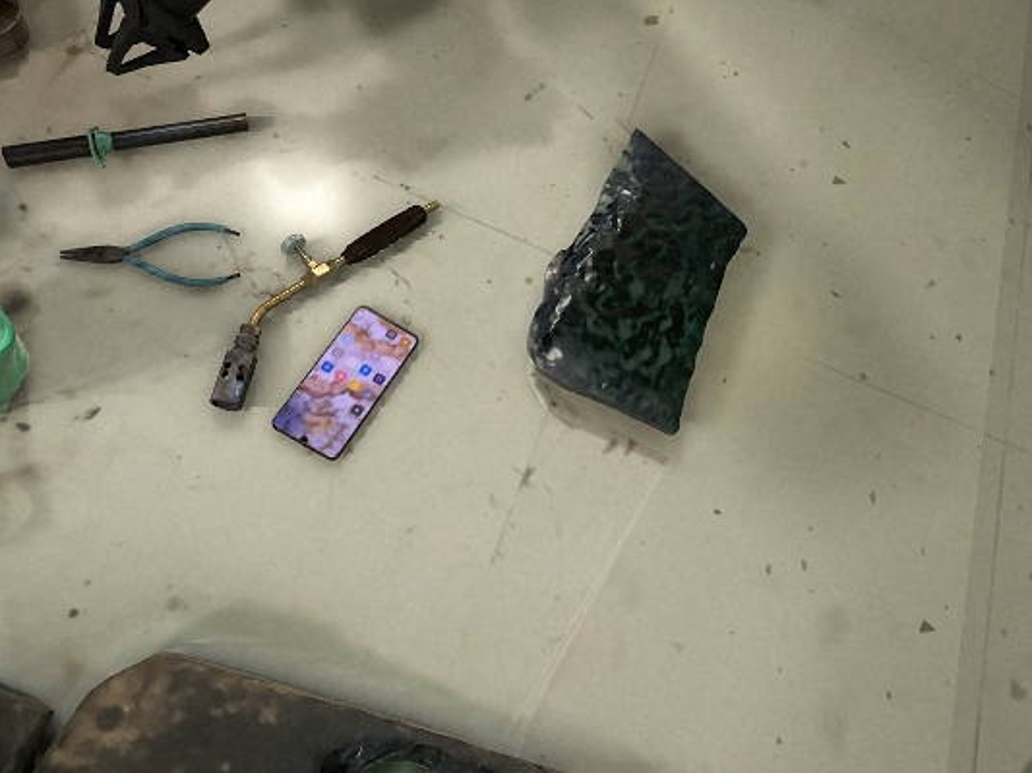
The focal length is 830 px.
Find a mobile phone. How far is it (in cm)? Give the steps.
Pixel: (364, 349)
Edges: (300, 445), (389, 319)
Apparent span = sqrt((389 - 300)^2 + (445 - 319)^2) = 154 px
Actual span: about 16.4 cm
Distance from the camera = focal length * actual span / apparent span = 830 * 16.4 / 154 = 88.4 cm
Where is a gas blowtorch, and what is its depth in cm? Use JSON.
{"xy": [239, 388], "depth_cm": 81.6}
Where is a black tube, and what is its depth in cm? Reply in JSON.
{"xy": [144, 138], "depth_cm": 88.5}
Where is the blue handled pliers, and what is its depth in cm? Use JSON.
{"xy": [88, 252], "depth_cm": 84.0}
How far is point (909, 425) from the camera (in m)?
1.062
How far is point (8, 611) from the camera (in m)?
0.724
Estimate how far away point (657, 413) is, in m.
0.922
